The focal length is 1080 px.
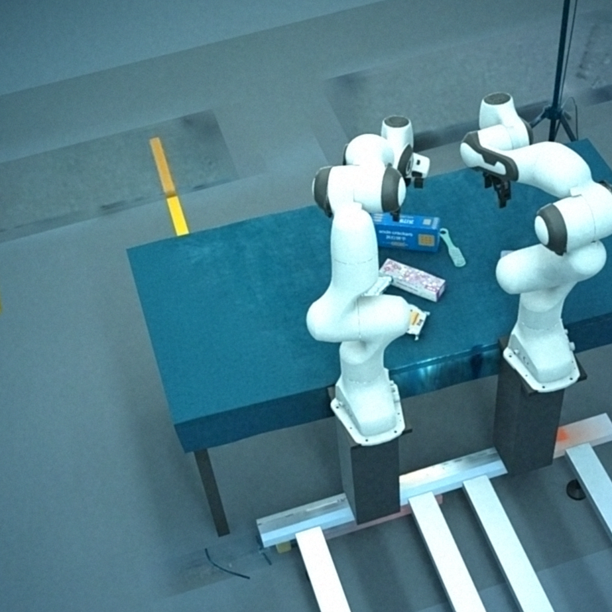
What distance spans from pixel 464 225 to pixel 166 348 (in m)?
0.987

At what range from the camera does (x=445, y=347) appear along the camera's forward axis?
301.3 centimetres

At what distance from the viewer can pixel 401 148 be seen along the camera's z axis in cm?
287.4

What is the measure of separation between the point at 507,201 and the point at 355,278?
1.022 metres

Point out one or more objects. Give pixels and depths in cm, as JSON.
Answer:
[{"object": "pink floral box", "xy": [427, 289], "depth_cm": 310.4}]

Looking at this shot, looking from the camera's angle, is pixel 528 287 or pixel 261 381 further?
pixel 261 381

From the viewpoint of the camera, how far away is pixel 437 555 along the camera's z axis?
317.8 cm

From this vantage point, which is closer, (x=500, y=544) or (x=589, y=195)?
(x=589, y=195)

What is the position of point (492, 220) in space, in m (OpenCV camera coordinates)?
(0.575, -0.264, 3.320)

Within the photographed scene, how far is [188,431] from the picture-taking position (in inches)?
116.57

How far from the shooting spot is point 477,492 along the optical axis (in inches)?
130.05

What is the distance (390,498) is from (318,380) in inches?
19.21

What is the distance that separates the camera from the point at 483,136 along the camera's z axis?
105.14 inches

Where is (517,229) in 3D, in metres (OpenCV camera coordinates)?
(0.646, -0.235, 3.287)

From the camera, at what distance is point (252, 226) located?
3390mm

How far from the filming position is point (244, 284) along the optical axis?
323.1 centimetres

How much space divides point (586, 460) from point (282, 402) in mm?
1036

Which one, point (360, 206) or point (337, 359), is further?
point (337, 359)
